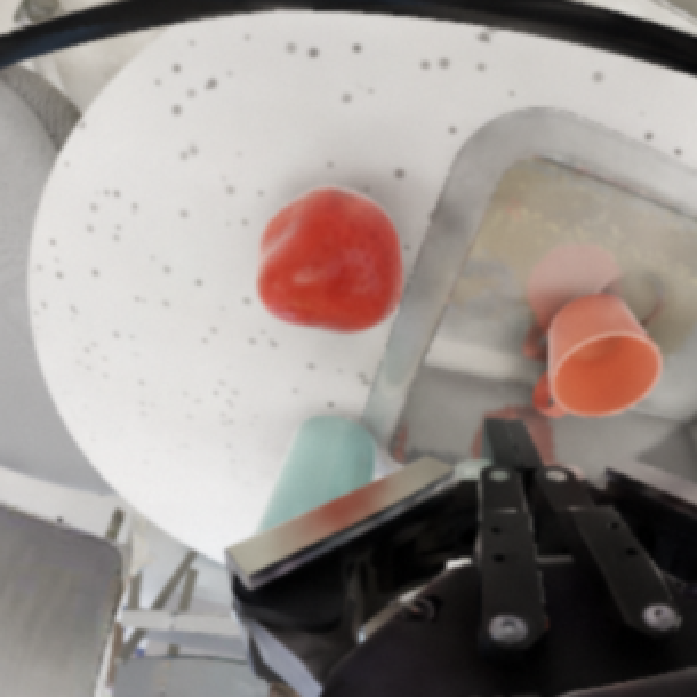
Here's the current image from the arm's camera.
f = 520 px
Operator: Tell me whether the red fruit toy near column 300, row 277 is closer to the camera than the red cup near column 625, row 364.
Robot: Yes.
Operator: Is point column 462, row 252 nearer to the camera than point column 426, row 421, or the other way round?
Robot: Point column 462, row 252.
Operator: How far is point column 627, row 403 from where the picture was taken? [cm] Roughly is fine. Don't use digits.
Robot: Twenty-four centimetres.
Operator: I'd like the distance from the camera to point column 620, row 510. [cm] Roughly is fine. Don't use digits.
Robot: Eleven centimetres.
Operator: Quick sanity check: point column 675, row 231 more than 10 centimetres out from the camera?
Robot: Yes.
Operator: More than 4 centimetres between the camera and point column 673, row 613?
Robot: Yes.
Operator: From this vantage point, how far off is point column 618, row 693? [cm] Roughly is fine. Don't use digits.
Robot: Four centimetres.
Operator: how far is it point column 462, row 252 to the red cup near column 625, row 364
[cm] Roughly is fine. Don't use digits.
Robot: Fifteen centimetres.
